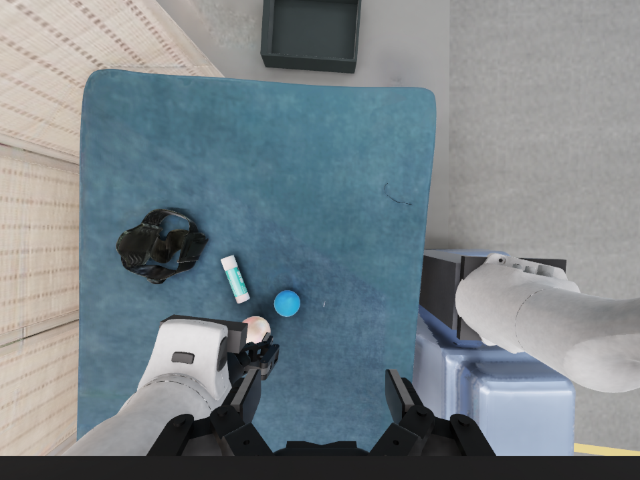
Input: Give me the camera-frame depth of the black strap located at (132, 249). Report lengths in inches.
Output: 18.7
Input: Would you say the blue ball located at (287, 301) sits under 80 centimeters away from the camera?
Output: Yep
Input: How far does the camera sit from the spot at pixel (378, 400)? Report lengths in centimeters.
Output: 51.6
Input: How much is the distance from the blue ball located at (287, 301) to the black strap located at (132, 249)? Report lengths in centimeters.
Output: 30.7
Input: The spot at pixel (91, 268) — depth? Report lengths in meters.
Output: 0.524
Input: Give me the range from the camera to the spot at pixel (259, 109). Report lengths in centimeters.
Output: 50.4
